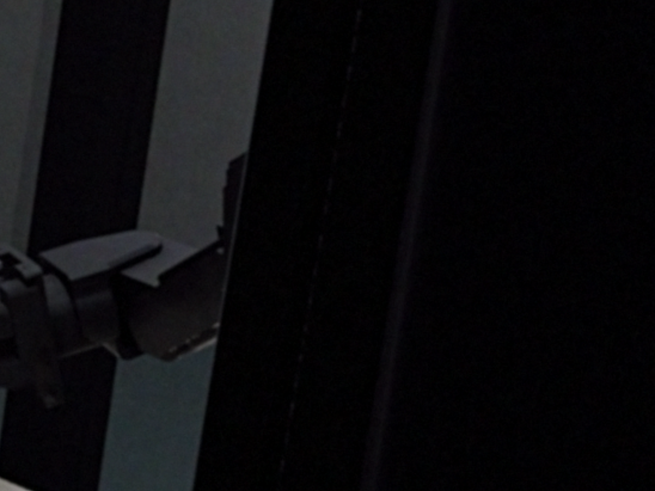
the point at <452, 115> depth (from camera) (feet) = 5.7
line length the point at <306, 94> to the point at <588, 102> (feet) = 0.5
depth to the point at <588, 102> (feet) = 5.7
measured depth of the point at <210, 302> (feet) = 10.6
greater camera distance (the point at <306, 94>, the point at <25, 295>) = point at <25, 295>
depth of the point at <331, 75> (feet) = 6.1
